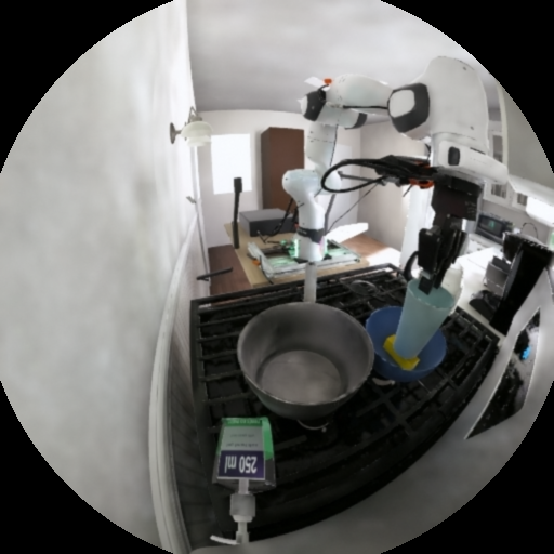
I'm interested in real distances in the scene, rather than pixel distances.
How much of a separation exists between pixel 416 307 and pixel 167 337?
0.508m

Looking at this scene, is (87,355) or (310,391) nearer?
(87,355)

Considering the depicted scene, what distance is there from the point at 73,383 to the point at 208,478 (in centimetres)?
20.2

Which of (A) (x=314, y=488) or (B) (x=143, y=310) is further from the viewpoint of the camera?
(B) (x=143, y=310)

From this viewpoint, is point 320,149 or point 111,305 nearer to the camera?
point 111,305

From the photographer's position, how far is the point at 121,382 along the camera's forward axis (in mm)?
198

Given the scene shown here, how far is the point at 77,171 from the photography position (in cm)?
13.9

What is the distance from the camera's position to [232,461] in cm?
16.1

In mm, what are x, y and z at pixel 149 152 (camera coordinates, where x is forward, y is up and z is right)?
(436, 367, -373)

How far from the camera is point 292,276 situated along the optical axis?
842 millimetres

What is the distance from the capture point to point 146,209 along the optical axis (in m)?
0.435

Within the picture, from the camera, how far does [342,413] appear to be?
29.8 centimetres

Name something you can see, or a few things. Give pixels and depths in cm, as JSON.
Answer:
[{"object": "light teal cup", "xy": [411, 324], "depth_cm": 26.4}, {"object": "steel saucepan", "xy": [278, 361], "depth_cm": 34.9}]

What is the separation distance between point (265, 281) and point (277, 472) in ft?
2.171

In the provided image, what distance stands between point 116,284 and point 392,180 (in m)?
0.975

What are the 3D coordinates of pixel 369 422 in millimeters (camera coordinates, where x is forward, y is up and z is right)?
(278, -265, 169)

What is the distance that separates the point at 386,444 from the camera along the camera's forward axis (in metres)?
0.217

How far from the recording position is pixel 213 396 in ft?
1.051
